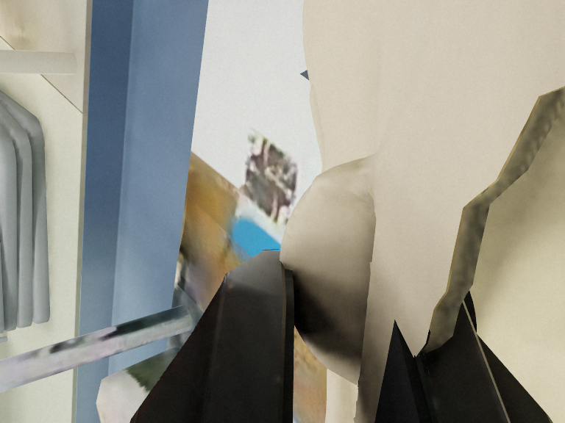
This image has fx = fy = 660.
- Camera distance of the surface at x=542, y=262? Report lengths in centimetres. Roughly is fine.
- Roughly 24 centimetres
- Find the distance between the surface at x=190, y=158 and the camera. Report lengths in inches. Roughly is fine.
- Roughly 22 inches
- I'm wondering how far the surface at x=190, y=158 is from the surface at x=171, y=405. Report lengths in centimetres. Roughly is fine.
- Roughly 50 centimetres
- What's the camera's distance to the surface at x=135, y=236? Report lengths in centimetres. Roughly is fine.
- Roughly 80 centimetres
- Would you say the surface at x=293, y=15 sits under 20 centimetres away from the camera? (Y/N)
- N
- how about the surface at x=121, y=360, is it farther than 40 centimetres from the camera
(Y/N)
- Y
